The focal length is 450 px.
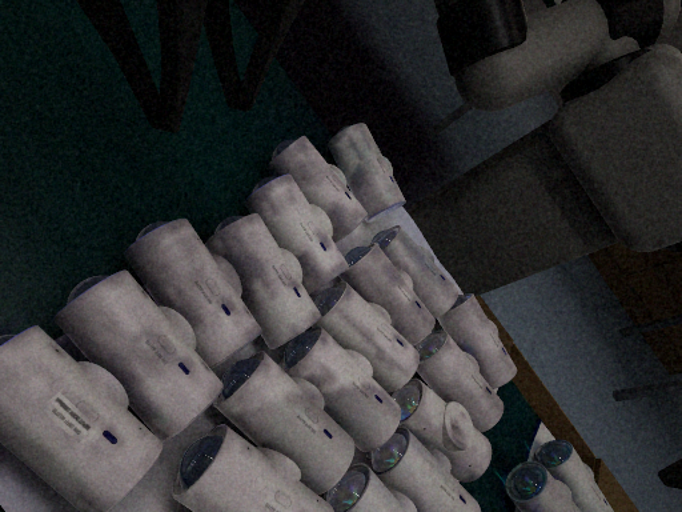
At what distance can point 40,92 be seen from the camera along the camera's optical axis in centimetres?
32.5

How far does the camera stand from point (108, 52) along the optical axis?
1.226ft

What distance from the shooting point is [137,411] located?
261 mm

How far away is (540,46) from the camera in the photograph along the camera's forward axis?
45.3 cm

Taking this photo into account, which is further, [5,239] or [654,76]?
[654,76]

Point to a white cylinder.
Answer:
(77,444)

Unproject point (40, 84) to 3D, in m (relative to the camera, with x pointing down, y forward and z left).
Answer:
(-0.125, 0.327, 0.219)

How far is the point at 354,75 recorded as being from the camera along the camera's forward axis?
2.010 metres

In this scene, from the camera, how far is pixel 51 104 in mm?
327

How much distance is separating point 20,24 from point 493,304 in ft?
6.388

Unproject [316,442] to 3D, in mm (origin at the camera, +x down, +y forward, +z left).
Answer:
(125, 301, 17)

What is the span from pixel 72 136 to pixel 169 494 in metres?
0.256

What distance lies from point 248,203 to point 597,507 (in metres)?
0.488

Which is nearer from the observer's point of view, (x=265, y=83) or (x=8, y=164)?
(x=8, y=164)

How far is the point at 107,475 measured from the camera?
22.3cm

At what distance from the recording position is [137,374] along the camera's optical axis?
253 millimetres

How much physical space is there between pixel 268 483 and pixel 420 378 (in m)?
0.225
